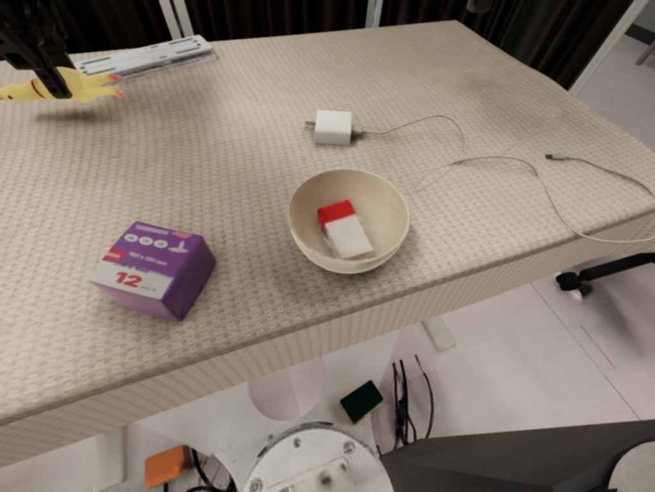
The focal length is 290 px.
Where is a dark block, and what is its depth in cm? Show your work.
Location: (366, 393)
Opposite edges: (345, 412), (378, 390)
Span in the image = sqrt((378 - 345)^2 + (412 - 390)^2) = 40 px
Actual span: about 11.0 cm
Depth = focal length * actual span / span in the image = 290 * 11.0 / 40 = 79.8 cm
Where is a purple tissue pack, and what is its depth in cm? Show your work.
Location: (132, 268)
Opposite edges: (130, 308), (177, 231)
Span in the image = sqrt((177 - 130)^2 + (308 - 231)^2) = 90 px
Actual span: about 7.8 cm
Depth = focal length * actual span / span in the image = 290 * 7.8 / 90 = 25.1 cm
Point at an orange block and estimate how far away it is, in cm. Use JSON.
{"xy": [158, 470], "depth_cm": 72.3}
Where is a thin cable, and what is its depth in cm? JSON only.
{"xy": [371, 132], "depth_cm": 41.4}
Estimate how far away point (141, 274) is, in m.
0.239
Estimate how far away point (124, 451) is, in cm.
76.3
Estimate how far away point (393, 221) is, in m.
0.297
